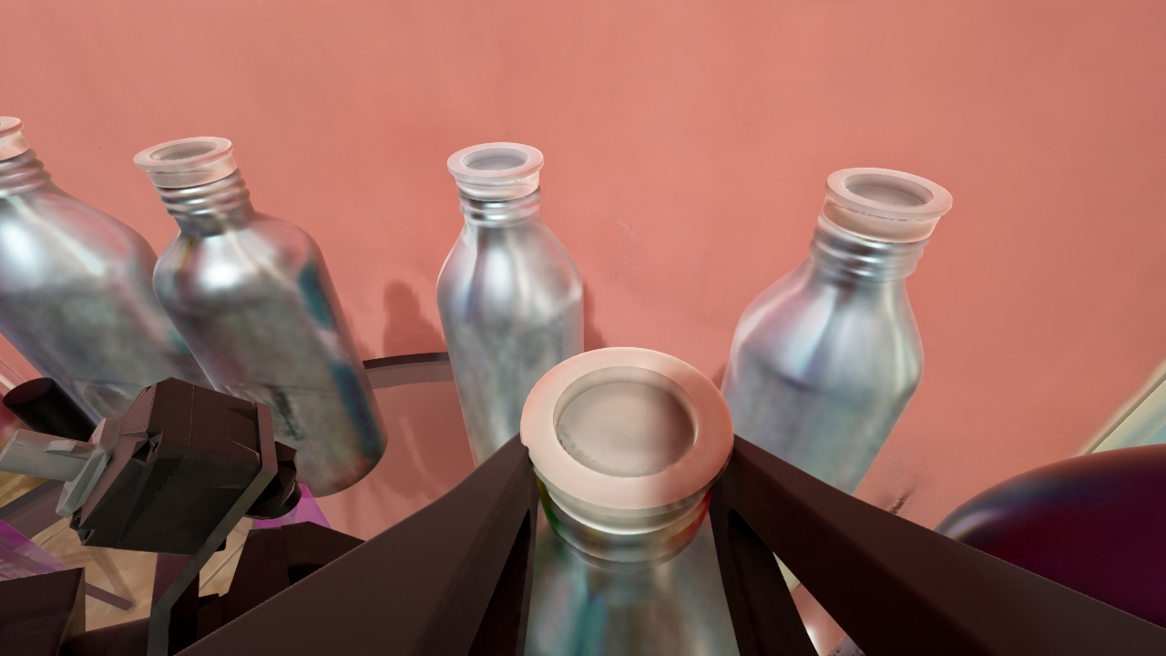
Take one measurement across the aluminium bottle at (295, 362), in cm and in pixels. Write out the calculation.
Actual size ≈ 18.9 cm
Opposite edges: (183, 187), (367, 474)
Size in pixels = √((367 - 183)² + (474 - 187)²) = 341 px
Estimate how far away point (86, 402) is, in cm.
24.7
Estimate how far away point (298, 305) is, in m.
0.240
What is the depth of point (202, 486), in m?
0.096
